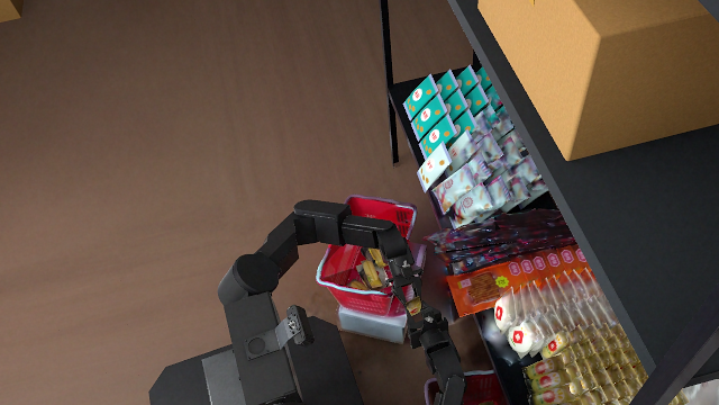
Taking the point at (718, 73) as the closer one, how much farther is the point at (622, 350) (centimetres)? A rough figure will do. Use a full sentence.
Answer: Relative to the camera, the point at (622, 350) is deeper than the point at (718, 73) by 72 centimetres.
How far is the point at (494, 284) from where the picture was taken (centimetres)? A rough figure will do. Use a full sentence.
Answer: Relative to the camera, the point at (494, 284) sits at a depth of 181 centimetres.
In the actual world, the point at (494, 284) is how far from the point at (589, 164) (centimetres)? A rough figure will do. Use a full sentence.
Answer: The segment joining the point at (494, 284) and the point at (589, 164) has a length of 89 centimetres.
How far from the camera would you say the point at (534, 52) is (centimetres)? A rough figure will do. Use a full sentence.
Answer: The camera is separated from the point at (534, 52) by 99 centimetres.
What's the camera's distance to the point at (506, 217) (centimetres)? A rough figure will do. Use a full sentence.
Answer: The point at (506, 217) has a depth from the camera of 181 centimetres.
please estimate depth for the point at (589, 164)
Measure in centimetres. A rough figure will do. Use a full sentence.
Answer: As far as I can tell, the point at (589, 164) is 97 centimetres from the camera.
Depth estimate for the point at (299, 358), please. Measure in centimetres. A rough figure will do. Use a full sentence.
Answer: The distance between the lens and the point at (299, 358) is 197 centimetres.
